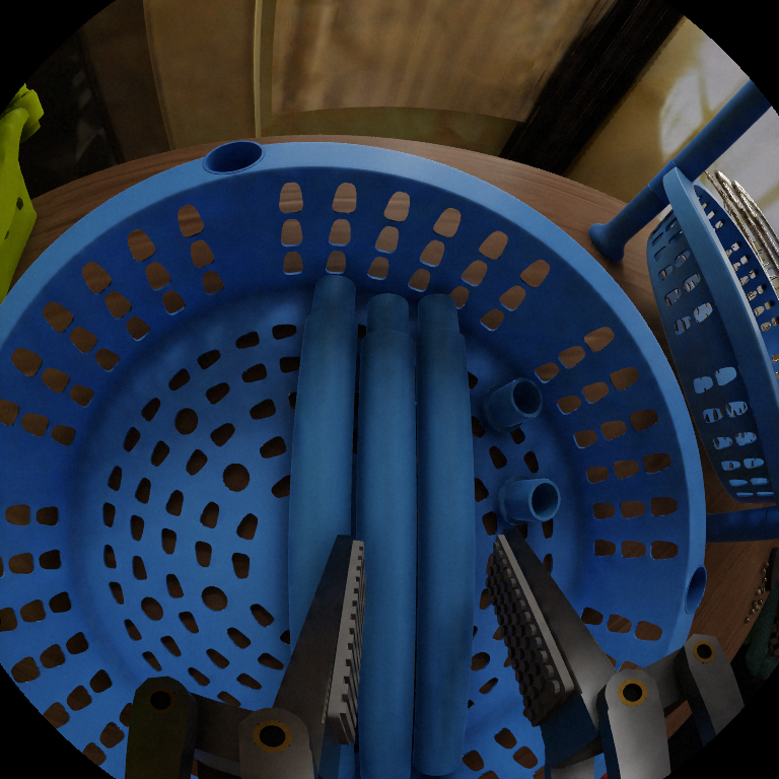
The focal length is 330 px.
Q: How far is the small blue cylinder at (542, 493) laterally from where the fingertips are in m? Use a full sentence.
A: The horizontal offset in the image from the tool tip to the small blue cylinder at (542, 493) is 0.053 meters right.
Q: How far is the blue basket tier at (245, 205) laterally from where the fingertips are in m? Use a full sentence.
A: The horizontal offset in the image from the tool tip to the blue basket tier at (245, 205) is 0.061 meters left.
Q: How far is the blue support rod at (306, 548) laterally from where the fingertips are in m? Use a full sentence.
A: The horizontal offset in the image from the tool tip to the blue support rod at (306, 548) is 0.038 meters left.
Q: How far is point (376, 156) laterally from where the fingertips are in m? Use a full sentence.
A: The horizontal offset in the image from the tool tip to point (376, 156) is 0.016 meters left.
Q: How far is point (228, 214) laterally from where the fingertips are in m? Use a full sentence.
A: The horizontal offset in the image from the tool tip to point (228, 214) is 0.067 meters left.
Q: How far is point (241, 214) laterally from where the fingertips are in m? Use a full sentence.
A: The horizontal offset in the image from the tool tip to point (241, 214) is 0.063 meters left.
Q: Tell me the along-axis distance from the gripper's tips to the small blue cylinder at (542, 493). [m] Use a full sentence.
A: The approach depth from the fingertips to the small blue cylinder at (542, 493) is about 0.037 meters.
Q: Tool tip moves 0.07 meters along its heading. Still short of the blue basket tier at (245, 205) afterwards?
A: No
